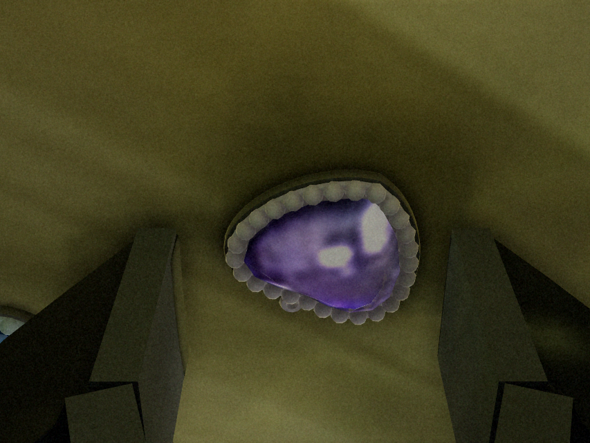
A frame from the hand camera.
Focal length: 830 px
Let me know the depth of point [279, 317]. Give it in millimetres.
Somewhere near 154 mm.
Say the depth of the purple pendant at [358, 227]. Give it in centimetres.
It's roughly 13.2 cm from the lens.
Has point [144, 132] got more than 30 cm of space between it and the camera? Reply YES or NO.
NO
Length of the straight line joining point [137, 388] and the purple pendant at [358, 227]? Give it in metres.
Roughly 0.046 m in a straight line.
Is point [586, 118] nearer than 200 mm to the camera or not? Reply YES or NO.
YES
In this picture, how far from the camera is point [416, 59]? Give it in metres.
I'd say 0.120 m.
